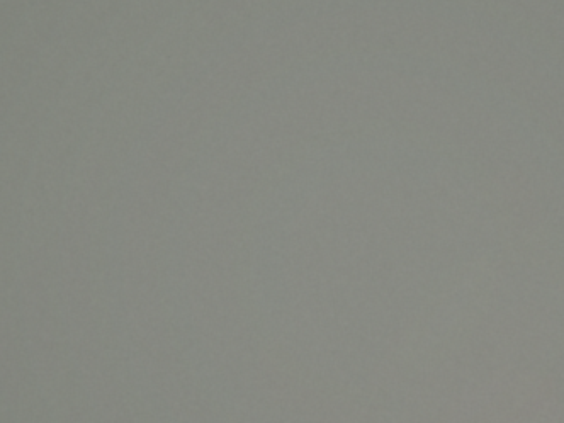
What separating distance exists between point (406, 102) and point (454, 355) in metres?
0.304

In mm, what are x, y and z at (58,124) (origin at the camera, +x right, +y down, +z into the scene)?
(-211, -82, 4007)

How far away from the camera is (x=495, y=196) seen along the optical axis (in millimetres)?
4421

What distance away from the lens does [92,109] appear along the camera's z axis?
4.030 metres

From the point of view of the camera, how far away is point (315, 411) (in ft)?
14.210

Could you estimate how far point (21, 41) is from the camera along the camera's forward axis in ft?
12.963

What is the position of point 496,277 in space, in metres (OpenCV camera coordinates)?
(0.226, 0.070, 4.455)

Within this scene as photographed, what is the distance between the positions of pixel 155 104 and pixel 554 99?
545 mm

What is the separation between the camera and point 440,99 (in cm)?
433.1

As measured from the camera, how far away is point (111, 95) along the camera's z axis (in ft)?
13.256

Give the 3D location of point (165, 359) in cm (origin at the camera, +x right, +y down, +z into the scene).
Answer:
(-11.5, 14.6, 417.6)

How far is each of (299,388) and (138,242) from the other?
11.52 inches

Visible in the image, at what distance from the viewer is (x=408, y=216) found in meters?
4.345

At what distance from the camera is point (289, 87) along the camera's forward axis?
4.189 m

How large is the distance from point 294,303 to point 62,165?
359mm

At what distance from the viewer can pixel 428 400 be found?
4.437 metres
